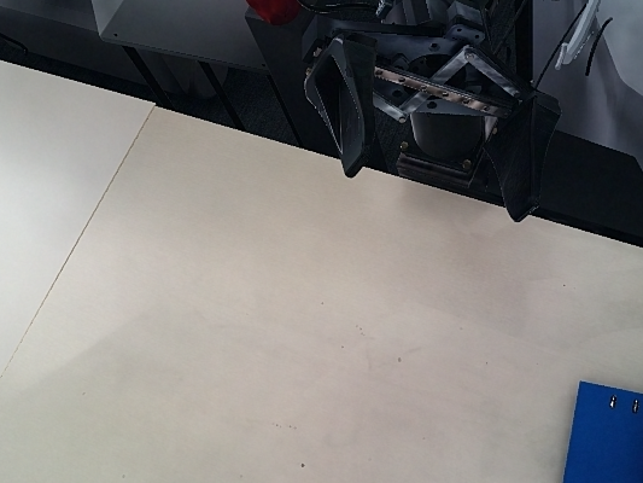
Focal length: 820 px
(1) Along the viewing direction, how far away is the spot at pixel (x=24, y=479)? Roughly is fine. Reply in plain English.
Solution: Depth: 0.85 m.
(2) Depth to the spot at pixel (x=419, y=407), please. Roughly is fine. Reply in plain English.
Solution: Roughly 0.79 m.
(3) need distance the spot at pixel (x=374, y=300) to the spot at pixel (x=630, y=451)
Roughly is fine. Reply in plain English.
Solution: The distance is about 0.28 m.
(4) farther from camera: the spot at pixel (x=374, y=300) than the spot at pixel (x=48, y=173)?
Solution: Nope
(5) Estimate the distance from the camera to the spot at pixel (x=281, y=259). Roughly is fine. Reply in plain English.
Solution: It's roughly 0.89 m from the lens.
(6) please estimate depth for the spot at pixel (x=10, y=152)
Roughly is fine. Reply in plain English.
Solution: 1.05 m or so.
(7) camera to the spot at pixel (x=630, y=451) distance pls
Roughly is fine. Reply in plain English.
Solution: That's 0.71 m.
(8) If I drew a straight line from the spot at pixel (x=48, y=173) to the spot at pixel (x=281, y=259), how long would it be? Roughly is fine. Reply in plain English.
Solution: It's about 0.34 m.
